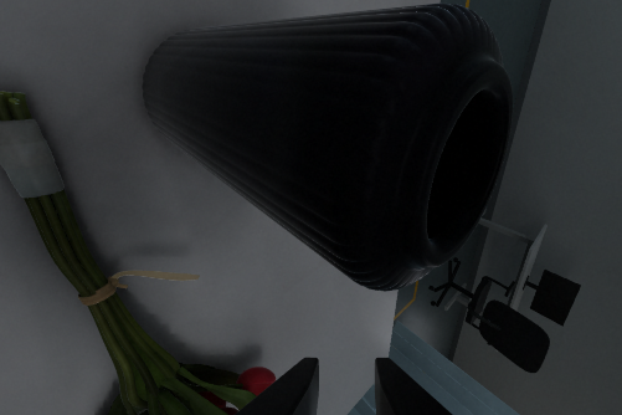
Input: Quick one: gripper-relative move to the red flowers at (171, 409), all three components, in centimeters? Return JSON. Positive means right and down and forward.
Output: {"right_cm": -13.2, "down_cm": 13.0, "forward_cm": 12.2}
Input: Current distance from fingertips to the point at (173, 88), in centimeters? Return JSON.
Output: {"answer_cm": 14.0}
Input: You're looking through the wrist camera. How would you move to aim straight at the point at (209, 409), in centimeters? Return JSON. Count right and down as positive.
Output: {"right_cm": -11.6, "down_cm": 15.1}
